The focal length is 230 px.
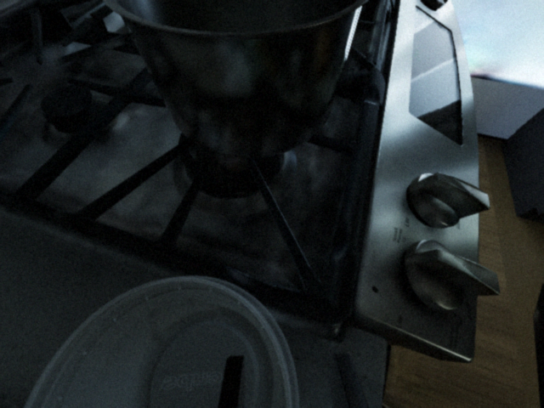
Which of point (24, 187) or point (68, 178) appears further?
point (68, 178)

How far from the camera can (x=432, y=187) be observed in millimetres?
192

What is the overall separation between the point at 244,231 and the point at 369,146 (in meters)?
0.151

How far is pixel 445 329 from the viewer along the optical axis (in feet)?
0.571

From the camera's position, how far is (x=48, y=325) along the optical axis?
17.8cm

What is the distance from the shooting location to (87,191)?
0.277 meters

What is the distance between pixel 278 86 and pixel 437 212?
16.5 centimetres

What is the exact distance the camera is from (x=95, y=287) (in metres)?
0.192

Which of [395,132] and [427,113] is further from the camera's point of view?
[427,113]

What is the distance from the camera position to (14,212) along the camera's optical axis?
0.692 feet

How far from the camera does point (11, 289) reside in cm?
19.0

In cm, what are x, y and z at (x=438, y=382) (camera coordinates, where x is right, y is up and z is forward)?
(63.1, -68.0, 88.6)

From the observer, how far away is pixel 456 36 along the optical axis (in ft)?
1.361

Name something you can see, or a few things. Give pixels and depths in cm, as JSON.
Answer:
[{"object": "range knob", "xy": [436, 274], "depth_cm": 16.7}]

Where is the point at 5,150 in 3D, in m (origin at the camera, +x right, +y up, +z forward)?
(-0.353, 0.072, 0.309)

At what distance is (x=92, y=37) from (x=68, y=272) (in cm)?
36.1

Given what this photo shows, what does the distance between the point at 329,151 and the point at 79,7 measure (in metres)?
0.512

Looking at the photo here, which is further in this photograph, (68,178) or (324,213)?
(68,178)
